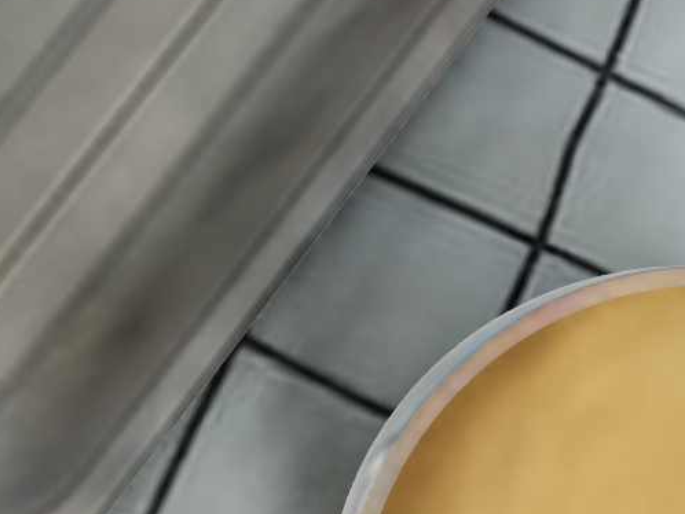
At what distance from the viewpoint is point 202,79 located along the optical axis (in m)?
0.227

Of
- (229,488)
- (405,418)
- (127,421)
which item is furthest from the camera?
(229,488)

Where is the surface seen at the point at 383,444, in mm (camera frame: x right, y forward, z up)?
(6, 183, -28)

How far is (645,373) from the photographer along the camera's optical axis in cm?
19.1

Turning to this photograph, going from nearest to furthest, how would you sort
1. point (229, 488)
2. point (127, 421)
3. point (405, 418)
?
point (405, 418), point (127, 421), point (229, 488)

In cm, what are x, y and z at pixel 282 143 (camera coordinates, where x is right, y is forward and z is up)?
(-1.1, 22.2, 2.0)

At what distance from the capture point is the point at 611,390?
7.47 inches

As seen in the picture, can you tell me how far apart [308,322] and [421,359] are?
0.024 metres

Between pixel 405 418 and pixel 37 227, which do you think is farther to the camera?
pixel 37 227

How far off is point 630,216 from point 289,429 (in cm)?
8.1

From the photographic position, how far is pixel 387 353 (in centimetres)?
23.7

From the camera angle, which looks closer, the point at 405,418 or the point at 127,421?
the point at 405,418

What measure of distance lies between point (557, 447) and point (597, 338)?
0.018 metres

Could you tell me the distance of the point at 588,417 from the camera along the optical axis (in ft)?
0.619

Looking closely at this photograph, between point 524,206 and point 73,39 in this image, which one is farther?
point 524,206

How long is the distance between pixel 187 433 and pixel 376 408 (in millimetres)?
37

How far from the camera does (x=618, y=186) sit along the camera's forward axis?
24.8cm

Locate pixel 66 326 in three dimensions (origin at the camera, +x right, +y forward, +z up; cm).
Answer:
(-5.0, 22.1, -1.2)

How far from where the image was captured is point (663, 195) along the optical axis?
0.823 feet

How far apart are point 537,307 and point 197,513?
83 mm

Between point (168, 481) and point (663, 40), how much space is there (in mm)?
130

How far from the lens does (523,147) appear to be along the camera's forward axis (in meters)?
0.244

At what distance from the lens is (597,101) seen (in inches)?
9.73
